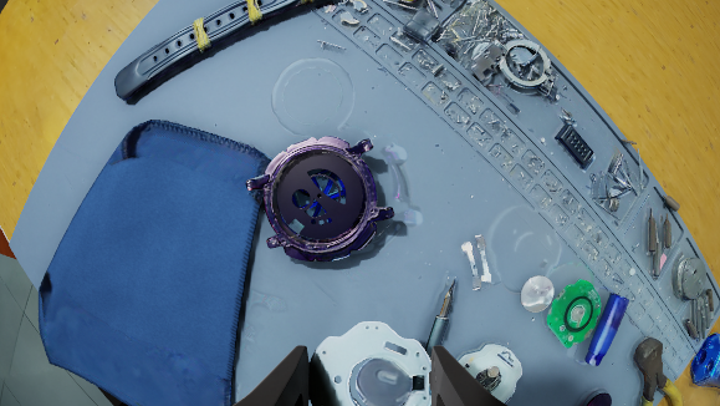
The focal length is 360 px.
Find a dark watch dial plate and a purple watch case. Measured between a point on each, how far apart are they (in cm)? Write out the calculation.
Dark watch dial plate: pixel (301, 178), depth ≈ 15.5 cm
Purple watch case: pixel (285, 234), depth ≈ 15.2 cm
Offset in the image plane ≈ 2.5 cm
Depth offset = 15.5 - 15.2 = 0.3 cm
Distance = √(offset in the image plane² + depth offset²) = √(2.5² + 0.3²) = 2.5 cm
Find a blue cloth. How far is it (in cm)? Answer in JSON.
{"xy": [169, 295], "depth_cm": 16.1}
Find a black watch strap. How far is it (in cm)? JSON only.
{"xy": [144, 67], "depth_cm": 15.3}
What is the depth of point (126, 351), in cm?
16.1
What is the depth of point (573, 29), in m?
0.171
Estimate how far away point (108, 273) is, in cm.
15.7
